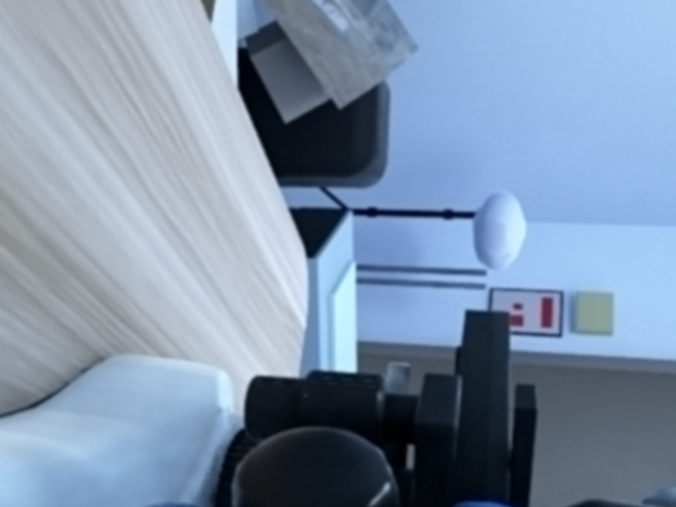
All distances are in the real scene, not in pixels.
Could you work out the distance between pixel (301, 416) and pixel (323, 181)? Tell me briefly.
Somewhere around 71.4 inches.
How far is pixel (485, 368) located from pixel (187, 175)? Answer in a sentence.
I get 9.6 inches.
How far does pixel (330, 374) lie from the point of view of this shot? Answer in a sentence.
I'd estimate 9.8 inches.
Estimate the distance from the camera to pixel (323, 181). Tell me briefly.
Looks like 80.4 inches.
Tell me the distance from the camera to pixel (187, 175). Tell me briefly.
Depth: 18.6 inches.
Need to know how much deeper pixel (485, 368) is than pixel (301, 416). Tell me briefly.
Around 1.7 inches deeper.
